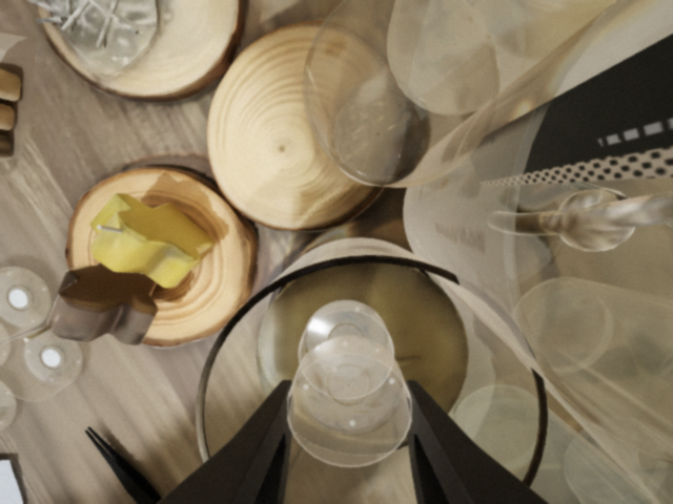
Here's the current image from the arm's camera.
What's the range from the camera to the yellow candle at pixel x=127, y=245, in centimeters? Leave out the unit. 11.9
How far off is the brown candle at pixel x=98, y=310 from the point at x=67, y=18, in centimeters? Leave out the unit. 13.5
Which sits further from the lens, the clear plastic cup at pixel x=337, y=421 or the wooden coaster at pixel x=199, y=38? wooden coaster
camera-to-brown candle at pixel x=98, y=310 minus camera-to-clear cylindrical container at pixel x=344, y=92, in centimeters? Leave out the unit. -2.5
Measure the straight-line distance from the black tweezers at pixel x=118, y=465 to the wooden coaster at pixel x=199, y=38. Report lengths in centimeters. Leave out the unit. 23.6
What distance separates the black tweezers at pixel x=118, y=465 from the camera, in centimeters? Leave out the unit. 18.7
